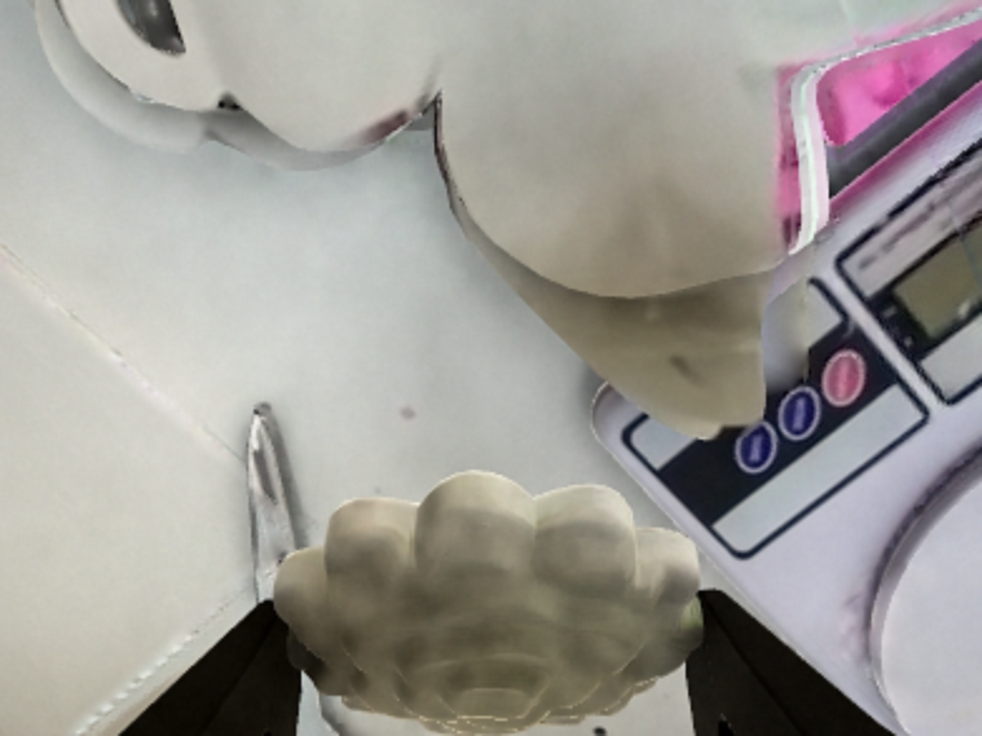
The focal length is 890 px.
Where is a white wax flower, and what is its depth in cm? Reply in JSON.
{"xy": [518, 649], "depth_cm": 9.0}
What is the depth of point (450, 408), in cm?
26.2
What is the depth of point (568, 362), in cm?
25.8
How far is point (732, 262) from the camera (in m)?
0.19
